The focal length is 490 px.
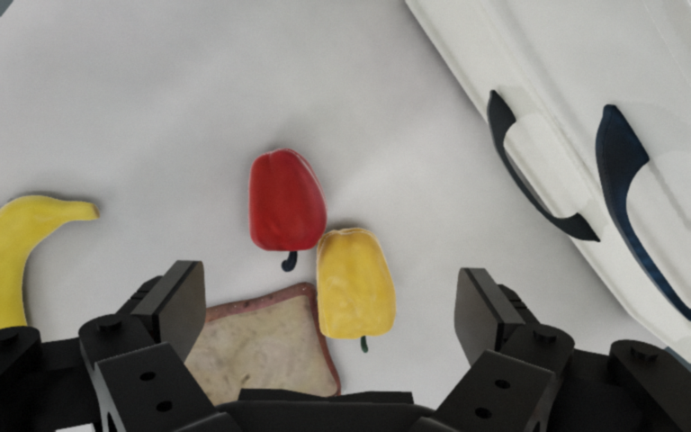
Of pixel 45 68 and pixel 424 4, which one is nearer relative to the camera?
pixel 424 4

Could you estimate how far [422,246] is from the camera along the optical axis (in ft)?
1.42

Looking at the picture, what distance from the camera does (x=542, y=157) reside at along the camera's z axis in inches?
13.14

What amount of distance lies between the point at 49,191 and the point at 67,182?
17mm

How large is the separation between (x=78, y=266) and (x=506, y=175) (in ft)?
1.25

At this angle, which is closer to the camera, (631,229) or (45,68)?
(631,229)

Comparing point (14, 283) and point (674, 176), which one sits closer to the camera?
point (674, 176)

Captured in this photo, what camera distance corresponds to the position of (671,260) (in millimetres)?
246

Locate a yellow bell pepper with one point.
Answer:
(363, 265)

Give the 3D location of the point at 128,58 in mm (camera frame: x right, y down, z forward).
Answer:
(-170, -123, 382)

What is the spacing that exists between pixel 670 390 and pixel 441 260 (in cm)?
34.8

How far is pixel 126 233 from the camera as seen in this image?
423 mm

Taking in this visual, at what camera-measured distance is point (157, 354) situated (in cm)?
8.6

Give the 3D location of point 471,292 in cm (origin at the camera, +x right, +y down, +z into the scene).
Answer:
(3.5, 2.1, 13.5)

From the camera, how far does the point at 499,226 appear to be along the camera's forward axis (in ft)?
1.40

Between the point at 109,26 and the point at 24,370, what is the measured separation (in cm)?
35.2

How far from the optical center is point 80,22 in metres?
0.37

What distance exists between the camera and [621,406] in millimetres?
99

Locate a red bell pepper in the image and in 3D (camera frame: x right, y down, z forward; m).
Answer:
[300,211], at (-0.033, -0.004, 0.359)
